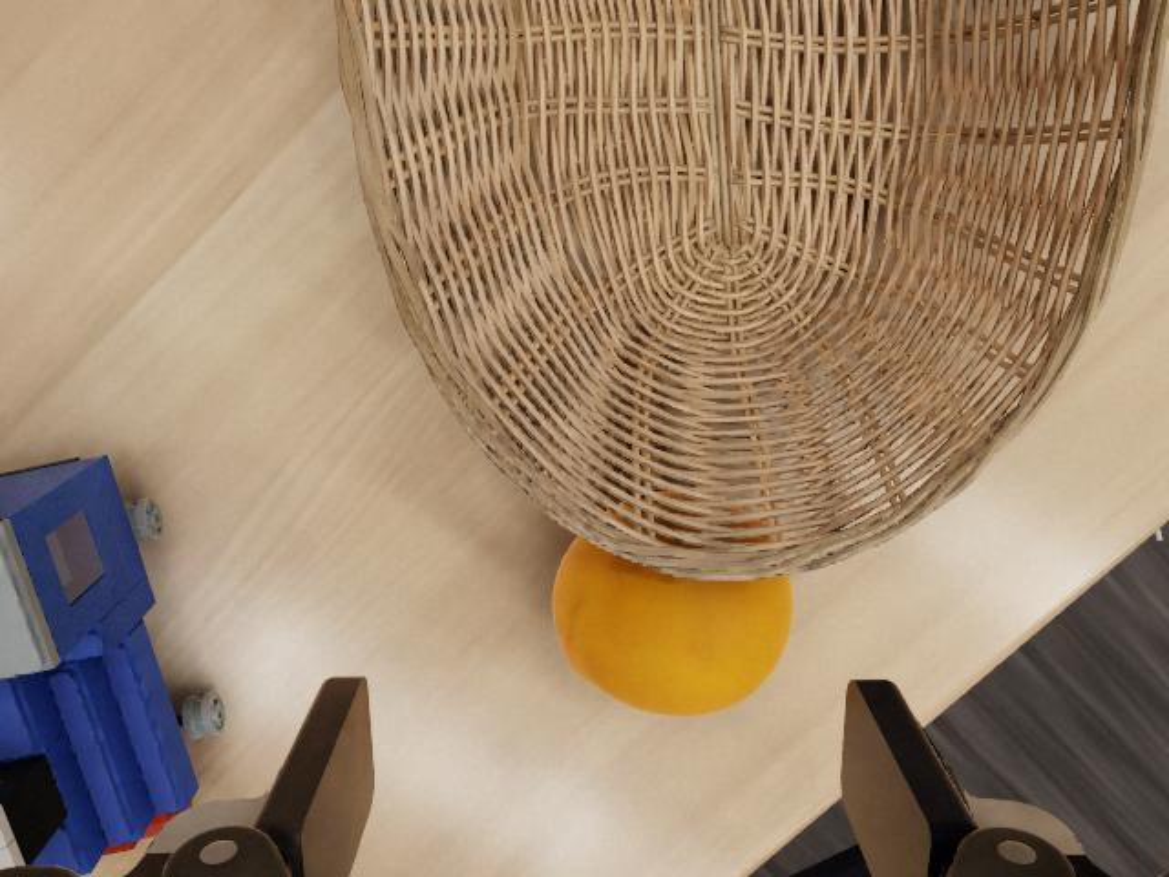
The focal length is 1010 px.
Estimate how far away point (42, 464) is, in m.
0.248
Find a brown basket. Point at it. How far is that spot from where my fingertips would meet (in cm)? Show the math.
Where the fingertips would meet: pixel (608, 710), depth ≈ 16.5 cm
Brown basket: pixel (727, 163), depth ≈ 24.5 cm
Forward = object depth - fingertip depth = 24.5 - 16.5 = 8.0 cm
Right of the fingertips ≈ 3.1 cm
Down from the fingertips ≈ -11.1 cm
Straight-line distance = √(forward² + right² + down²) = √(8.0² + 3.1² + (-11.1)²) = 14.0 cm
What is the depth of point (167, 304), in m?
0.250
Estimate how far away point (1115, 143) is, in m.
0.201
